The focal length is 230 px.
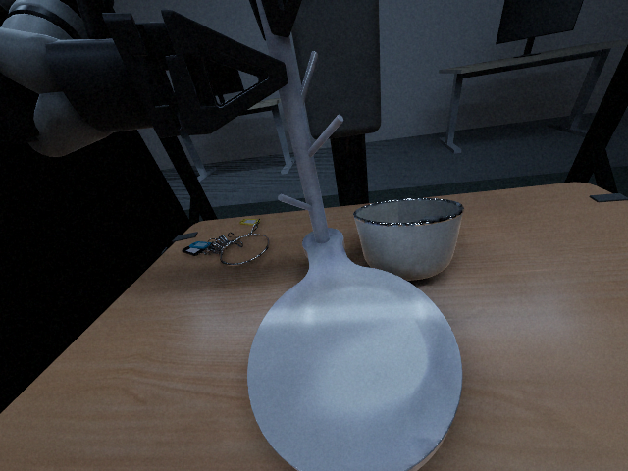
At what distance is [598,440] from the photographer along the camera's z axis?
139mm

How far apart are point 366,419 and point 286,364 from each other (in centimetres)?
7.1

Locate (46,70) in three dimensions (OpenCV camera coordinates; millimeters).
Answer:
(-167, -104, 158)

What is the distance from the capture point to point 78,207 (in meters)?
1.085

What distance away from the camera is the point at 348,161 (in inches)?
26.59

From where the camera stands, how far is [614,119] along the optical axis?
86.7cm

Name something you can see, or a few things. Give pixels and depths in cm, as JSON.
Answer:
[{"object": "silver key ring", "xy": [196, 250], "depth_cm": 44.3}, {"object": "white peg stand", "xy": [389, 355], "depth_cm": 17.1}, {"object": "white bowl", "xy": [397, 228], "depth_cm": 23.3}]

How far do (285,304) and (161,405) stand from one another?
148mm

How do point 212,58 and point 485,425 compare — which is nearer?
point 485,425

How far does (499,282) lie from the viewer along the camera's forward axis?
0.252 metres

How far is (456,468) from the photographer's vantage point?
0.147 metres

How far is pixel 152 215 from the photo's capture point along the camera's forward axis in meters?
1.447

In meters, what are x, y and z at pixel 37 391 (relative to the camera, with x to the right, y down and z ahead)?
(-0.298, 0.171, 0.274)

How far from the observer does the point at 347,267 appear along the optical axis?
0.848ft

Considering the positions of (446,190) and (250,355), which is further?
(446,190)

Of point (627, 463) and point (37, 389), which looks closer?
point (627, 463)

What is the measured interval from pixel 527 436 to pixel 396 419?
104 mm

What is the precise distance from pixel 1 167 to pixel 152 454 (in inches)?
50.91
